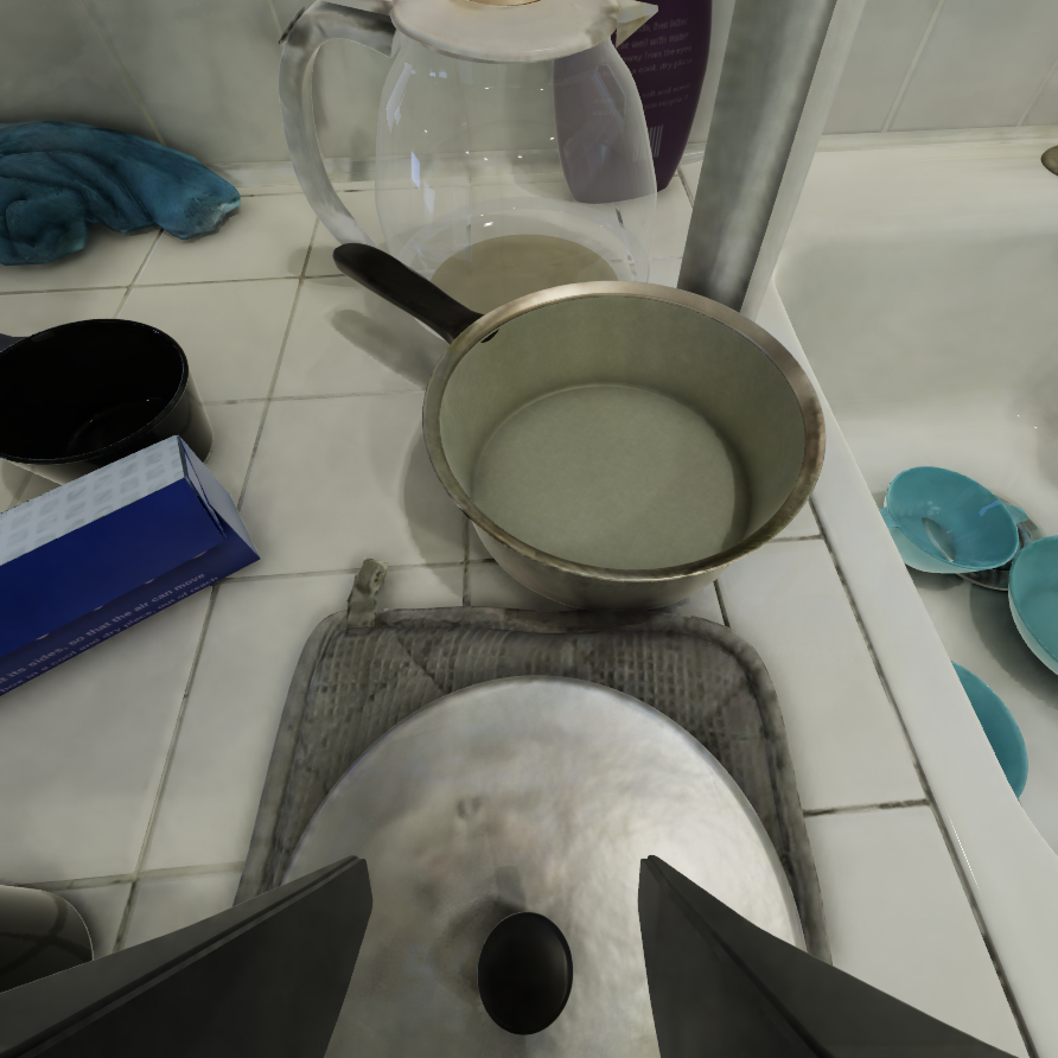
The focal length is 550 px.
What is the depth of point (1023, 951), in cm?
17.6
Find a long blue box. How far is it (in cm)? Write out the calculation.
Location: (36, 586)
Opposite edges: (32, 498), (106, 639)
Span in the image = sqrt((106 - 32)**2 + (639 - 498)**2) = 159 px
True span ~ 6.2 cm
Depth = focal length * true span / span in the image = 550 * 6.2 / 159 = 21.4 cm
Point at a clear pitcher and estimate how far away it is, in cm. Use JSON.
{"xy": [547, 204], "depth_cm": 24.7}
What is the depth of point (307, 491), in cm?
27.6
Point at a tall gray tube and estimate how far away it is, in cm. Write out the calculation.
Location: (751, 183)
Opposite edges: (720, 77), (827, 115)
Span in the image = sqrt((827 - 720)**2 + (115 - 77)**2) = 114 px
True span ~ 4.4 cm
Depth = focal length * true span / span in the image = 550 * 4.4 / 114 = 21.2 cm
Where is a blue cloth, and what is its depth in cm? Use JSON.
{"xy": [43, 205], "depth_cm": 37.3}
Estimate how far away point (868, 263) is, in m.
0.422
